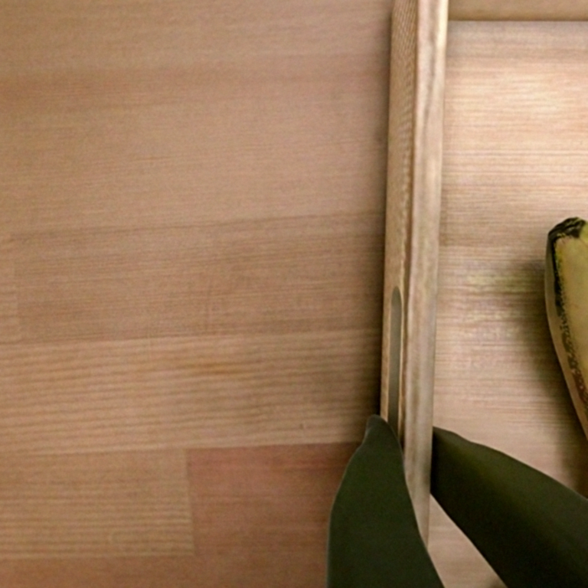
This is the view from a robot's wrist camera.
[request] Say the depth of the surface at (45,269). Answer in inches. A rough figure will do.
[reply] 6 in
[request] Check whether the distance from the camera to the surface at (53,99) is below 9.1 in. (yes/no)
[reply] yes
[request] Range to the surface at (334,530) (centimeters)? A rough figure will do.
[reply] 8 cm
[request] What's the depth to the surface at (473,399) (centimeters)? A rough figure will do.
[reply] 16 cm
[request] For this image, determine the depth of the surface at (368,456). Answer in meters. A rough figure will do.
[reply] 0.11 m
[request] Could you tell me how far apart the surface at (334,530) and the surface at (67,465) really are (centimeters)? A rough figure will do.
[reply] 13 cm
